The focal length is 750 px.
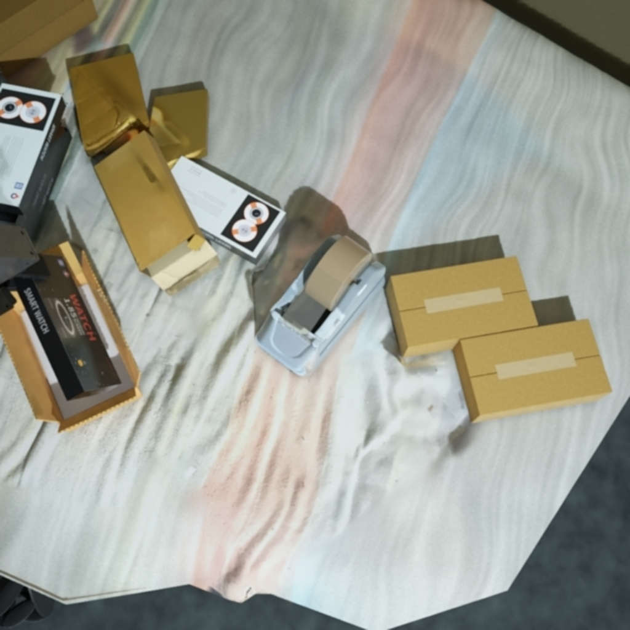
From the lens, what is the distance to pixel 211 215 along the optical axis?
1.192 m

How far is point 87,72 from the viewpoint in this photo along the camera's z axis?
4.162 feet

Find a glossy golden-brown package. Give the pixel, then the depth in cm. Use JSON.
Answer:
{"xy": [103, 125], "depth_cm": 123.4}

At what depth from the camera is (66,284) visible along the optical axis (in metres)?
1.019

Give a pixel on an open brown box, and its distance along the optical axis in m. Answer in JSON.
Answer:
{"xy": [170, 219], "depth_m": 1.131}

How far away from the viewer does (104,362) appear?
1013mm

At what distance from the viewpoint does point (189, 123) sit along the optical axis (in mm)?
1252

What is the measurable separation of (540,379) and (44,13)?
998 mm

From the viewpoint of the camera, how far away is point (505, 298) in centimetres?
113.7

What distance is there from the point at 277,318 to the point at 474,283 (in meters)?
0.309

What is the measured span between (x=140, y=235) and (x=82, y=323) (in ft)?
0.642

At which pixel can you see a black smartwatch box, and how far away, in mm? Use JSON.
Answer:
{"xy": [80, 348], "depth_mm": 974}

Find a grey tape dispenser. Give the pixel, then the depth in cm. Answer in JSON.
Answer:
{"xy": [290, 344], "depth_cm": 110.2}

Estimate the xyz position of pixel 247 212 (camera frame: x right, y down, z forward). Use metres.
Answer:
(-0.108, -0.164, 1.197)

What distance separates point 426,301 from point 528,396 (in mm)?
203

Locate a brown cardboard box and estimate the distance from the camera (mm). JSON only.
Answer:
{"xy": [467, 295], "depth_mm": 1136}

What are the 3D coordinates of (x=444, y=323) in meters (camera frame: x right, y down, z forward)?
(0.194, 0.013, 1.118)

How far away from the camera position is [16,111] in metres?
1.142

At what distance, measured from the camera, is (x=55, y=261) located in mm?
1022

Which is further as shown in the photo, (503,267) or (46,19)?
(46,19)

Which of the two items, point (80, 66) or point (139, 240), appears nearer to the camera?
point (139, 240)

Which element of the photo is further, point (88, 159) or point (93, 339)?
point (88, 159)
